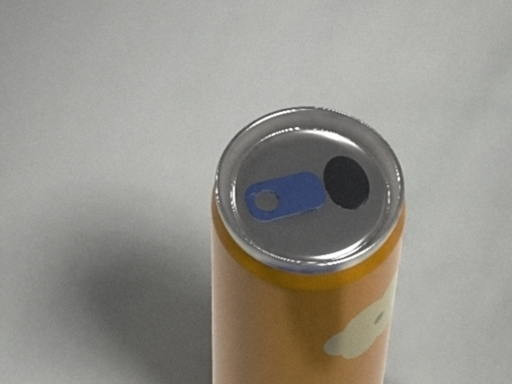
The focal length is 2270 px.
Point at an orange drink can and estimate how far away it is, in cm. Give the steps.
Pixel: (314, 278)
Edges: (212, 292), (394, 292)
Size in pixels = 394 − 212 = 182 px
Physical size ≈ 5.6 cm
Distance = focal length × physical size / size in pixels = 2270 × 5.6 / 182 = 69.8 cm
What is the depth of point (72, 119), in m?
0.841
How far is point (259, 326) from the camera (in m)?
0.687
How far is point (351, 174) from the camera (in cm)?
67.2
